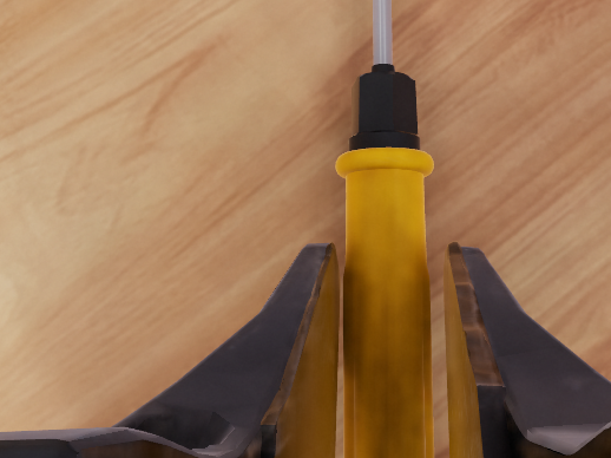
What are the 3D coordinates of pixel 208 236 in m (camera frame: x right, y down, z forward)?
(-0.024, 0.002, 0.189)

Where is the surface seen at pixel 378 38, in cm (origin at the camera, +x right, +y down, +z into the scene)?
(1.5, -3.9, 15.1)

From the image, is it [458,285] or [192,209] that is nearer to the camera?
[458,285]

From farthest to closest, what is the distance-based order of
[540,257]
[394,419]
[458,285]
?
1. [540,257]
2. [394,419]
3. [458,285]

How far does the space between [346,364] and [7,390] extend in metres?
0.10

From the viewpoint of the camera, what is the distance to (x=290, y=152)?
187 millimetres

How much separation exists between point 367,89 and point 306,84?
0.04 meters

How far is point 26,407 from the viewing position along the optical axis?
19.4 cm

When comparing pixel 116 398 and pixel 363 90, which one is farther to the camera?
pixel 116 398

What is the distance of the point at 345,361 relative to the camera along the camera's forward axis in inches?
5.70

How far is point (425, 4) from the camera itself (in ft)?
0.60

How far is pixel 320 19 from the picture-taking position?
184mm

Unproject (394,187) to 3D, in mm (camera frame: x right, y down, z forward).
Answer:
(17, -8, 142)

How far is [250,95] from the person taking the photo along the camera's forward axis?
186 mm

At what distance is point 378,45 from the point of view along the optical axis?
151mm

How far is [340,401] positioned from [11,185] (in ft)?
0.32

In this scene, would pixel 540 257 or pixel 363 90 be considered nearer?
pixel 363 90

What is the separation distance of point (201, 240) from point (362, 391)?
0.07 m

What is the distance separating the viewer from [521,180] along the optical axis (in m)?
0.18

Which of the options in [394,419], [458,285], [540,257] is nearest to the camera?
[458,285]

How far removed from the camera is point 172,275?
0.625 feet

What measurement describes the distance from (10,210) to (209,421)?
132 millimetres

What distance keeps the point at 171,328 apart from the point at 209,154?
4.4cm
